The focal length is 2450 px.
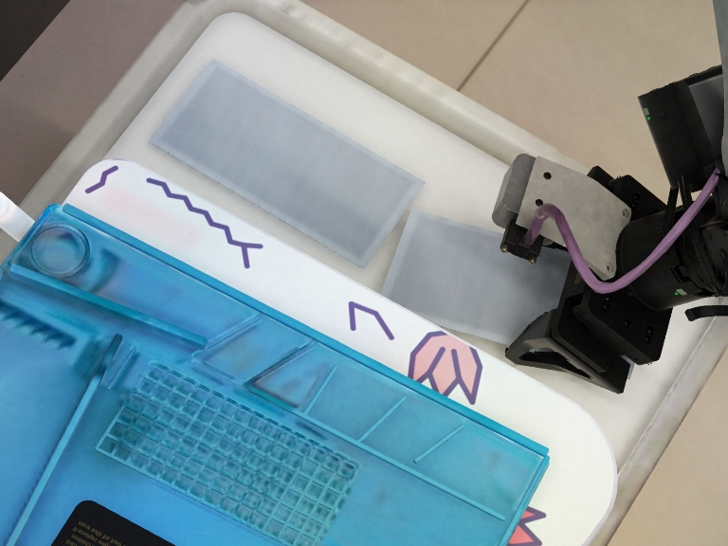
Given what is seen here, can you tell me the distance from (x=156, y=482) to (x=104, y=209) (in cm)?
15.9

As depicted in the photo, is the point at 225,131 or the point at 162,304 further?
the point at 225,131

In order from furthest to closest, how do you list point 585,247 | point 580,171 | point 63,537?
1. point 580,171
2. point 585,247
3. point 63,537

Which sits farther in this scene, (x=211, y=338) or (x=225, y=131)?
(x=225, y=131)

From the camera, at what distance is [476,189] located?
1.610m

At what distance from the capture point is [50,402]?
1246mm

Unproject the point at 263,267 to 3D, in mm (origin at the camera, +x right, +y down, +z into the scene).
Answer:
(-53, -3, 1296)

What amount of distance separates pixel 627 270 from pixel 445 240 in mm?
156

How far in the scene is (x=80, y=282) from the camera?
127.8 centimetres

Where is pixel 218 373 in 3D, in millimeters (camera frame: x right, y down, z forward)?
(-75, 52, 1260)

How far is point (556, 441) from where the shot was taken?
126.6 centimetres

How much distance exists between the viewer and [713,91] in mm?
1381

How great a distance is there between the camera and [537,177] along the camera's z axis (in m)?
1.462

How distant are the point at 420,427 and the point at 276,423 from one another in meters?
0.074

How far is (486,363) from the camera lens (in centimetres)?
128.3

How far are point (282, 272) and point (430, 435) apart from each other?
0.394ft

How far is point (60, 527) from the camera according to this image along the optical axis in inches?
47.86

